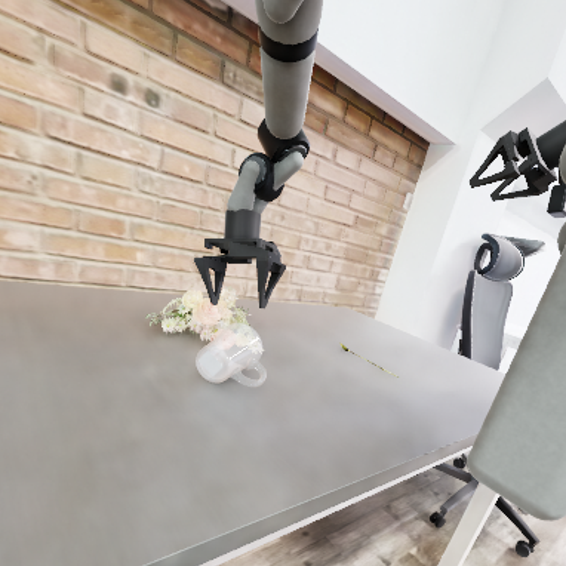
Give the 3D distance separating the clear glass cup at column 243, row 351 and the chair at column 505, row 260. Give it in centimeters. Use a full sentence. -> A straight line from the clear glass cup at column 243, row 351 to the chair at column 505, row 260 would be 143.0cm long.
Give the 3D distance separating point column 528, row 359 and point column 428, row 359. Give it in centimeters. Use a full sentence. -> A straight line from point column 528, row 359 to point column 428, row 359 would be 71.8cm long.
Give the 3D distance separating point column 434, row 54 and point column 70, row 369. Give it in centimeters. Use a full sentence. -> A straight line from point column 434, row 54 to point column 70, row 369 would be 137.8cm long.
Give the 3D distance separating point column 178, row 295 and point column 497, row 126. Give it in centimeters. Use a full sentence. -> A straight line from point column 178, row 295 to point column 497, row 126 would be 128.2cm long.
